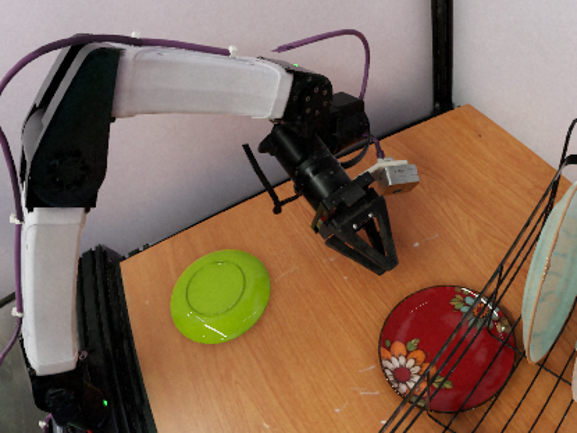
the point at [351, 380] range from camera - 43.3 cm
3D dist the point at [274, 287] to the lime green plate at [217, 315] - 8.6 cm
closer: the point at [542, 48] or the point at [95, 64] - the point at [95, 64]
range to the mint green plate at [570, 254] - 37.0 cm
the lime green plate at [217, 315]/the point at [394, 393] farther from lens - the lime green plate at [217, 315]
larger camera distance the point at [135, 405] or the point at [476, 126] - the point at [476, 126]
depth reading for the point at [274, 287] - 54.2 cm
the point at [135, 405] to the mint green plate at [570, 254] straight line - 57.4 cm
